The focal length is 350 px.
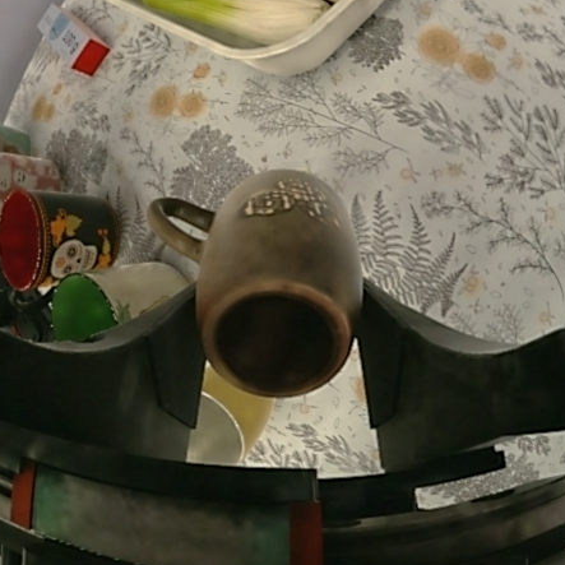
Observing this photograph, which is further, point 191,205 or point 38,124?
point 38,124

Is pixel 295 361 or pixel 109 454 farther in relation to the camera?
pixel 295 361

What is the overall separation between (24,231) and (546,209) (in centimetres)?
53.9

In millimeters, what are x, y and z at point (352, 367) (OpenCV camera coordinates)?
(63, 78, 304)

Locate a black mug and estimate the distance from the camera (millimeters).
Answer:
[33,227], 338 millimeters

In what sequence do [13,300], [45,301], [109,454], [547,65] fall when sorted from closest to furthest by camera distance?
[109,454] < [547,65] < [13,300] < [45,301]

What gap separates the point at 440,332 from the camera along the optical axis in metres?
0.082

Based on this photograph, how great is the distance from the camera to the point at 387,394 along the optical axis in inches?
3.97

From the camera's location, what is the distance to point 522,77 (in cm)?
21.4

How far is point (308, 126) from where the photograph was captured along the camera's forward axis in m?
0.284

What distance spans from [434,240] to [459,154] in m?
0.076

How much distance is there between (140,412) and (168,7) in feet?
1.301

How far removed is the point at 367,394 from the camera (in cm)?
12.4

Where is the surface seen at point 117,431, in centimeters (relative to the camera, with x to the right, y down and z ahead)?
(-3.6, 3.4, 6.6)

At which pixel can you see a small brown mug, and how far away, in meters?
(293, 239), 0.095 meters

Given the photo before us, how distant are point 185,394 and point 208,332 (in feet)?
0.109

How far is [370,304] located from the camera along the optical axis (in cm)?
11.9

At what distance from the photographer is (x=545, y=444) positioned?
251 mm

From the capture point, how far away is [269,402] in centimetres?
28.5
